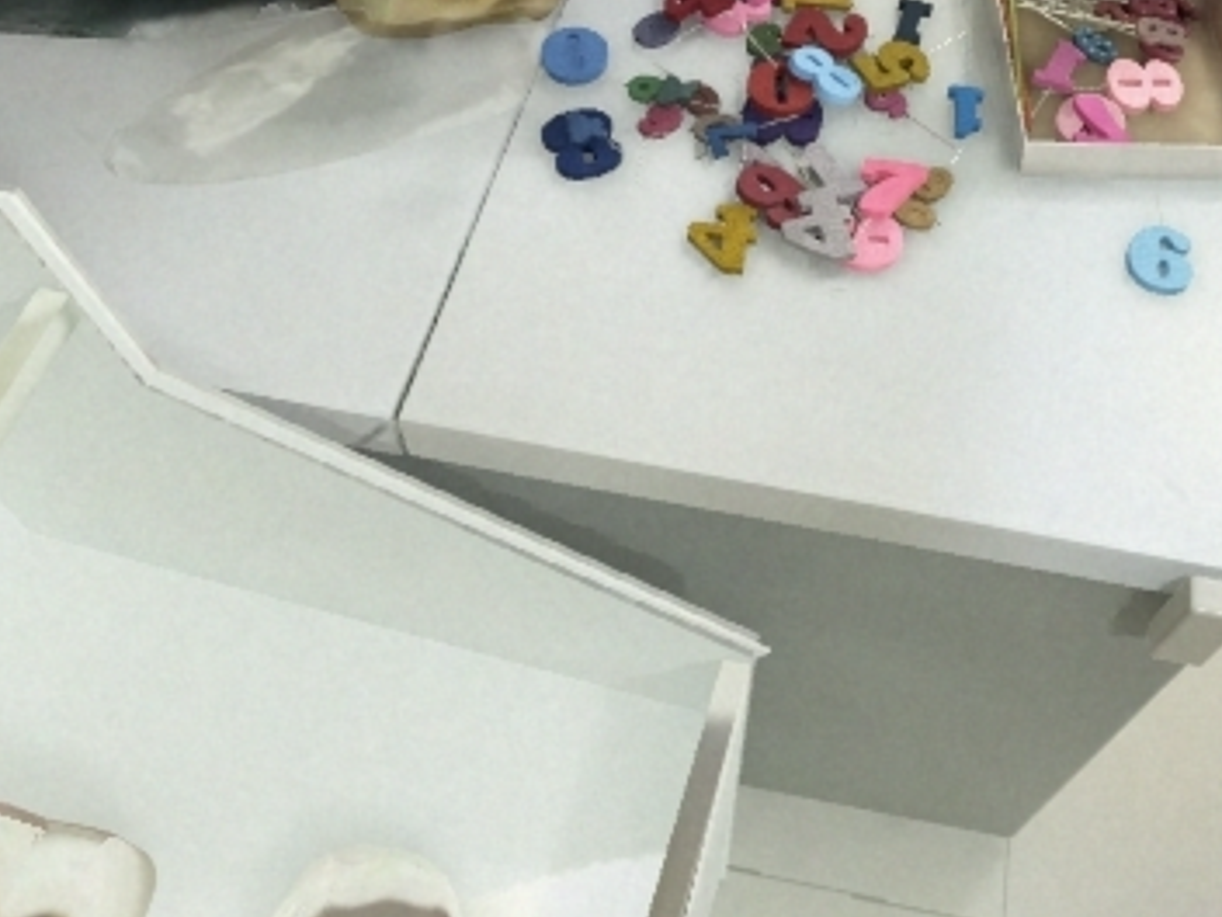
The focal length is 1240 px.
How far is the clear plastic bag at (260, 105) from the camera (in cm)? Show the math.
Physical size ≈ 41.6 cm
Edge pixels: (104, 148), (544, 27)
Apparent size = √((544 - 104)² + (148 - 27)²) = 456 px
Distance = focal length × physical size / apparent size = 1240 × 41.6 / 456 = 113.1 cm
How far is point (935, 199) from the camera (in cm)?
114.1
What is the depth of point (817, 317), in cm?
106.8
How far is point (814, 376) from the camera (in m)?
1.03
